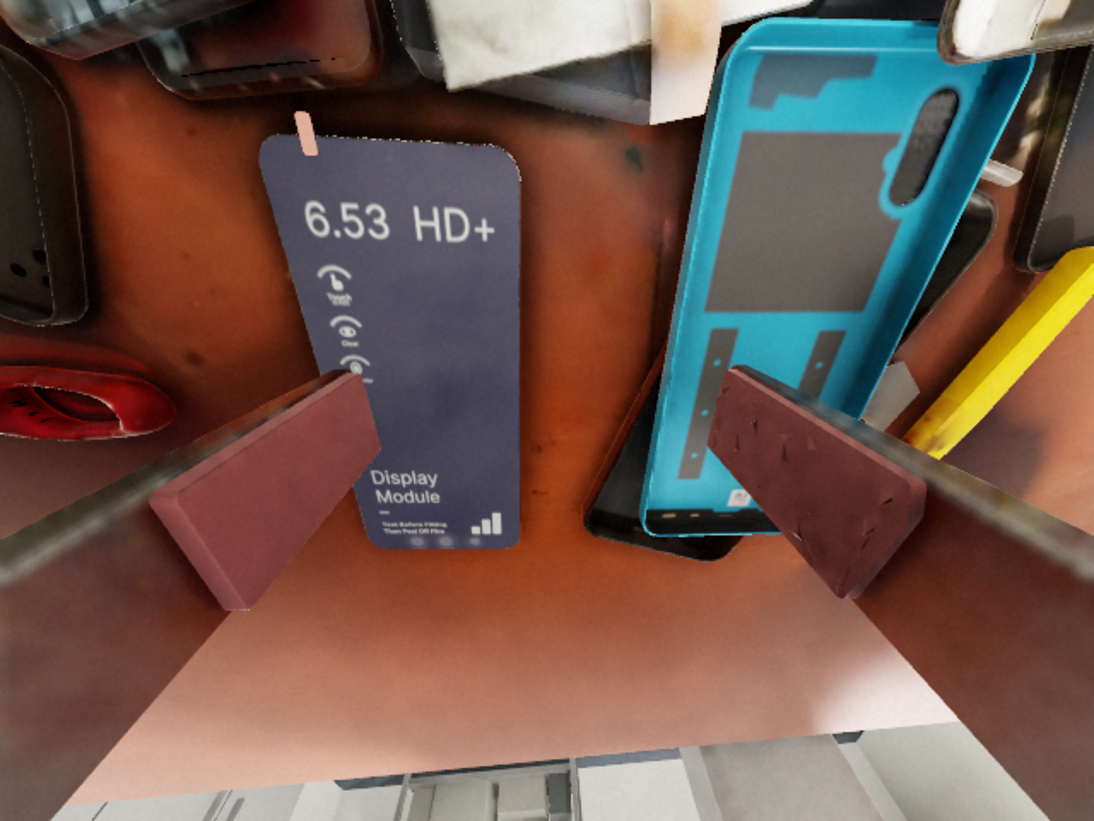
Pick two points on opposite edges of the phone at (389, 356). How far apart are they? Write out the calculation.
Physical span ≈ 16.2 cm
Endpoints: (389, 140), (389, 549)
Apparent span = 549 - 140 = 409 px
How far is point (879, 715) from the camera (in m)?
0.280
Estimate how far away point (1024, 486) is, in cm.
16.7
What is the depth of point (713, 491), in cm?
14.5
